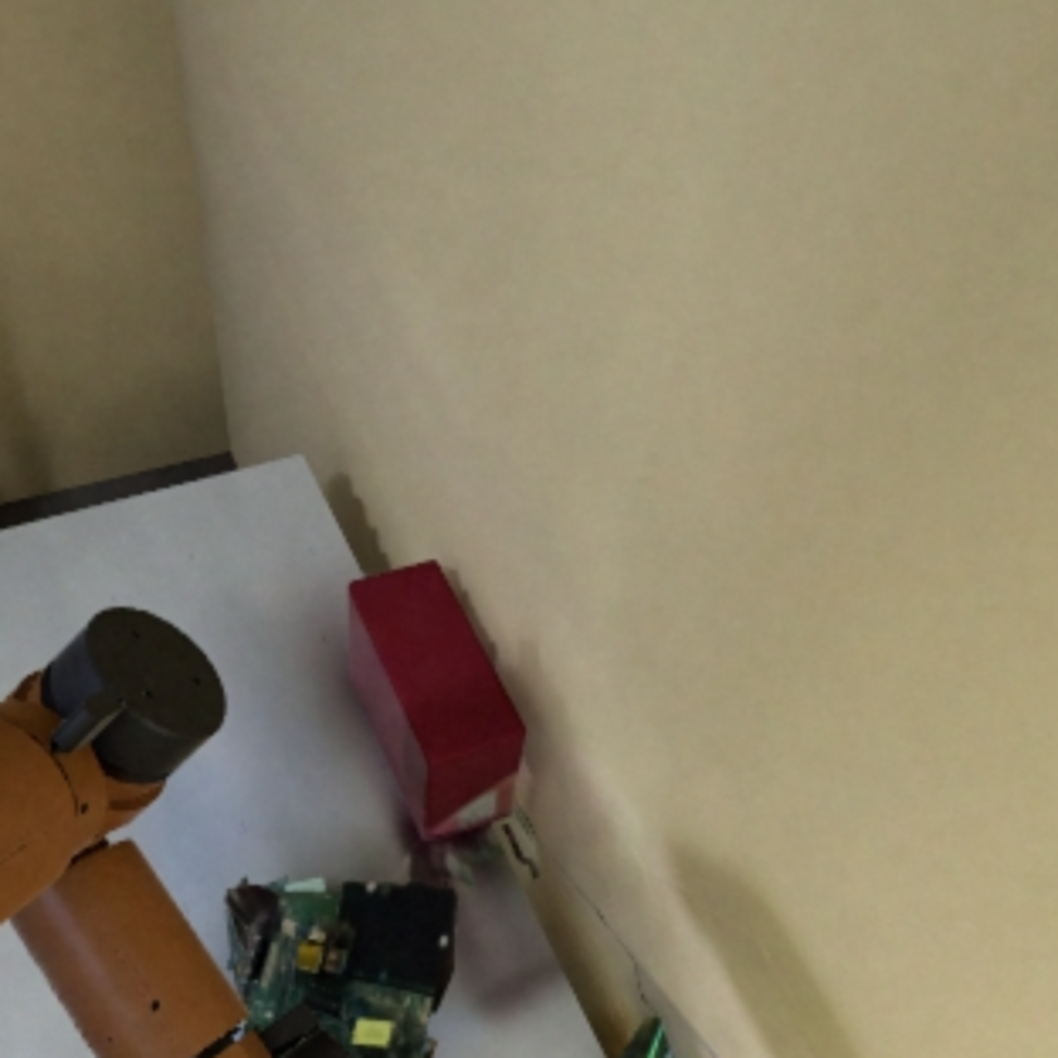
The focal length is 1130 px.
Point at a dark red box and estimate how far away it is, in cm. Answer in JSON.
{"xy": [445, 730], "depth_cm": 101.5}
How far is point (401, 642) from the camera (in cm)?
106.9
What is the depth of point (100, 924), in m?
0.66
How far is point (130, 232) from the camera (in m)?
1.97
